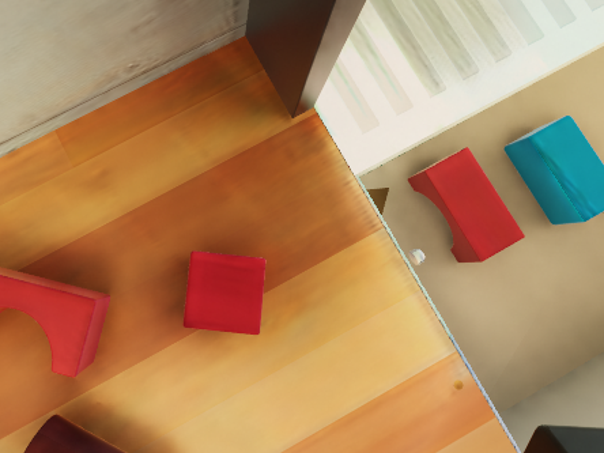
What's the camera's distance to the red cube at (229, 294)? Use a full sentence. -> Looking through the camera, the red cube at (229, 294) is about 19.2 cm away.
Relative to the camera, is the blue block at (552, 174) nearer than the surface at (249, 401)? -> No.
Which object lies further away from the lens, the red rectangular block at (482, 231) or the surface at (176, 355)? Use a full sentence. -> Looking at the red rectangular block at (482, 231) and the surface at (176, 355), the one further back is the red rectangular block at (482, 231).
